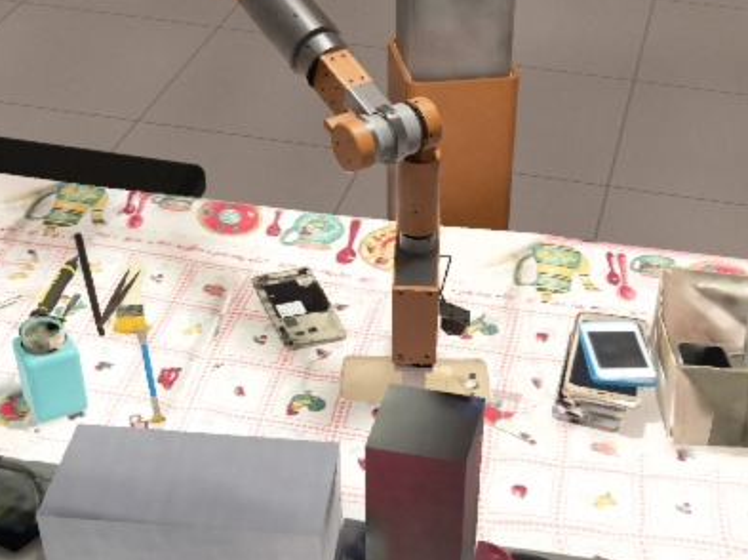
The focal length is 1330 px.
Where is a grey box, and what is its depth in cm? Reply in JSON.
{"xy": [149, 490], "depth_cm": 113.2}
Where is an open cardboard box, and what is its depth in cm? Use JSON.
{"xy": [728, 303], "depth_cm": 144.9}
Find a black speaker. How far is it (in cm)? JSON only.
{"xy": [415, 460], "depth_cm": 106.7}
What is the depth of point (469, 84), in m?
1.593
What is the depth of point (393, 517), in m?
1.112
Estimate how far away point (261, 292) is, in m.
1.512
